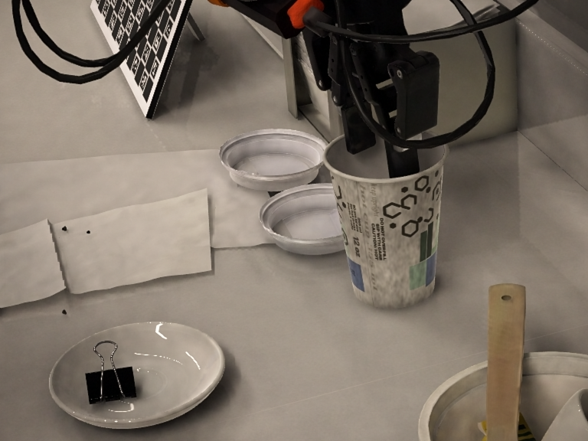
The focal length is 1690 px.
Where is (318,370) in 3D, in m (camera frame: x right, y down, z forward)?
(0.017, 0.104, 1.173)

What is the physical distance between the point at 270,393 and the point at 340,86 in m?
0.22

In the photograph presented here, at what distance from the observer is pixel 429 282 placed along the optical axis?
123.9 cm

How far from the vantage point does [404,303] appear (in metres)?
1.23

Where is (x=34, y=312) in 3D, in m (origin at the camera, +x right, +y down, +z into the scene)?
(-0.195, 0.069, 1.275)

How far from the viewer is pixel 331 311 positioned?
124.0cm

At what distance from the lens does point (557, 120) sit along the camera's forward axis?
4.570 ft

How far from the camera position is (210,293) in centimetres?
127.8

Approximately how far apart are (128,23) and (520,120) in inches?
16.95

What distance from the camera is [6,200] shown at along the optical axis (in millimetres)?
1438

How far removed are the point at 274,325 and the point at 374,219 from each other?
0.11m

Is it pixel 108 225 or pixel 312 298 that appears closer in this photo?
pixel 312 298

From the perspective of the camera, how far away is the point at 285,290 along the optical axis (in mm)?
1272

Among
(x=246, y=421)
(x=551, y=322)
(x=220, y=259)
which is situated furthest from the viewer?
(x=220, y=259)

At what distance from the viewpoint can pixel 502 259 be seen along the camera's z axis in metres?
1.29

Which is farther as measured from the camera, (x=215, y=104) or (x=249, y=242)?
(x=215, y=104)

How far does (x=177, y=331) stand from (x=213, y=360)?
48 millimetres

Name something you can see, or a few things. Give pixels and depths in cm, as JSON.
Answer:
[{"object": "wooden spatula", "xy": [499, 327], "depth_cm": 108.5}, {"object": "black binder clip", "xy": [101, 379], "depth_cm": 114.8}, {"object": "white paper", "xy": [174, 245], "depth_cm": 133.6}, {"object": "shallow white container", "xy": [272, 159], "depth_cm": 146.1}]
